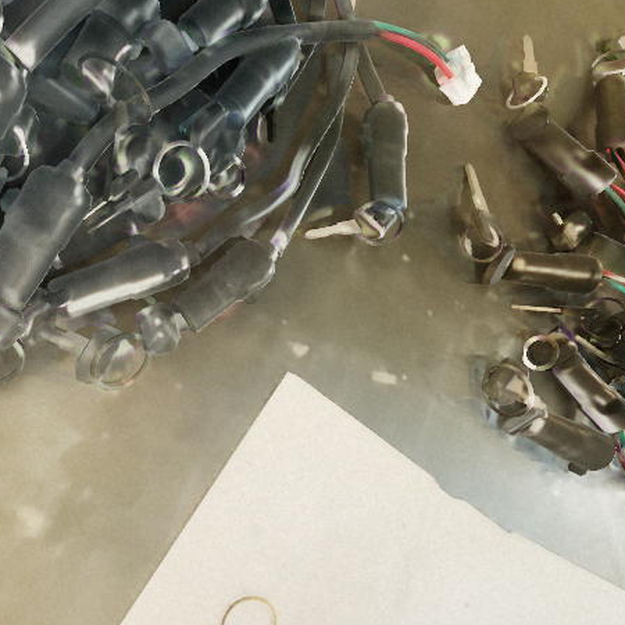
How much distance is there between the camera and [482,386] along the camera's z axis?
0.279m

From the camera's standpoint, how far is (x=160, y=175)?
195mm

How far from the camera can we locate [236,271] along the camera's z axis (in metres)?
0.199

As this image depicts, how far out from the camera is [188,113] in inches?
8.13

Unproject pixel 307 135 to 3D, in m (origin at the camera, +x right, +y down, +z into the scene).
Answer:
(-0.013, -0.088, 0.244)

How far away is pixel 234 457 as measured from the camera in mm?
205

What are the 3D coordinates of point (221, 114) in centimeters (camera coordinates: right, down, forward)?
(-4.4, -7.9, 18.5)

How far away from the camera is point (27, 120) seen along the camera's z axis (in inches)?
5.94

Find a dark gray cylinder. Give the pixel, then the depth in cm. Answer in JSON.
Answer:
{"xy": [27, 261], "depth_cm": 14.4}

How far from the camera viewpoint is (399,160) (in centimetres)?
24.8

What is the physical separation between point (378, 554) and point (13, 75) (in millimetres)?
252

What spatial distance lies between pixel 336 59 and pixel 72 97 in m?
0.148

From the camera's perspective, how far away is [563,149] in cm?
30.8
